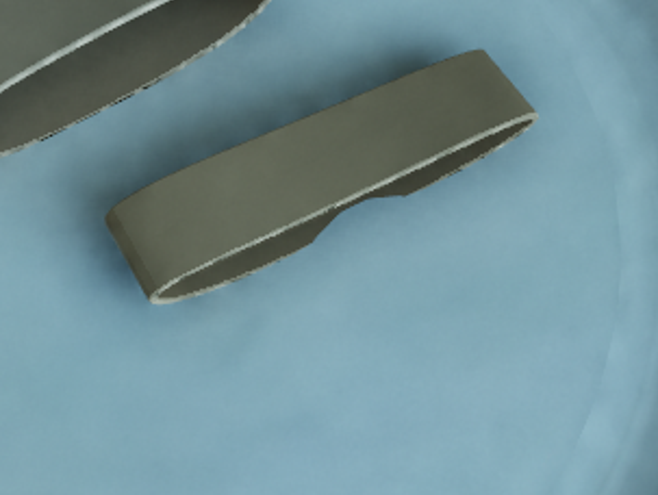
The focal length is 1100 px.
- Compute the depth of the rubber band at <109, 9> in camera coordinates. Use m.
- About 0.142 m.
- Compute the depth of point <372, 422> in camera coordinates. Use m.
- About 0.138 m.
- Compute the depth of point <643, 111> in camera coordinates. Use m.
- About 0.155 m.
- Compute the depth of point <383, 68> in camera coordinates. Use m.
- About 0.157 m.
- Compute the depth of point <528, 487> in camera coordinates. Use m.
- About 0.134 m.
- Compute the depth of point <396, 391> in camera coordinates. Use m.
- About 0.139 m.
